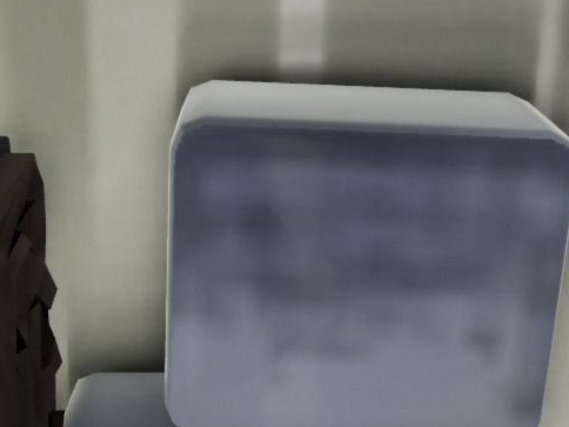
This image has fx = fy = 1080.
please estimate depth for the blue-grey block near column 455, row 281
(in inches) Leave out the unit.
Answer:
3.4
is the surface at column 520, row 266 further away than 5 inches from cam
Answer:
no
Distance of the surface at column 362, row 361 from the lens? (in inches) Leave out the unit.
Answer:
3.5
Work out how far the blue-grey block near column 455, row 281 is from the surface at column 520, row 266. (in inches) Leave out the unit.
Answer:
0.2
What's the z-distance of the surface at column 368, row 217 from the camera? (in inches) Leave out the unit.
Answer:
3.3
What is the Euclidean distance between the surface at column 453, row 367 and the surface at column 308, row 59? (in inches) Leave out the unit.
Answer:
1.2
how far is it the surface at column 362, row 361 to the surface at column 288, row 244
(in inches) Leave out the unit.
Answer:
0.5
